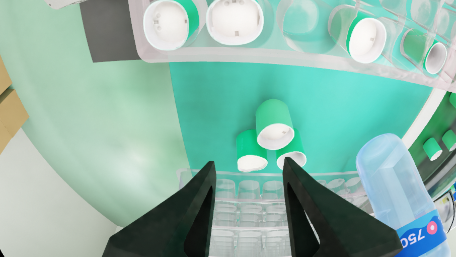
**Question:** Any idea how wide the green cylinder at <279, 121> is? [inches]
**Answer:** Approx. 1.2 inches.

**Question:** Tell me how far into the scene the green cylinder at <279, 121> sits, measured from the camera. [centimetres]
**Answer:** Approx. 14.2 centimetres.

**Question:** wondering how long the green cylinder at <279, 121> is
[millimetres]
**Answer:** Approx. 44 millimetres.

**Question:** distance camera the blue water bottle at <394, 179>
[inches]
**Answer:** Approx. 5.8 inches.

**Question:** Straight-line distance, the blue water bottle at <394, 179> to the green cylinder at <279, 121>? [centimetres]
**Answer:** Approx. 14.7 centimetres.

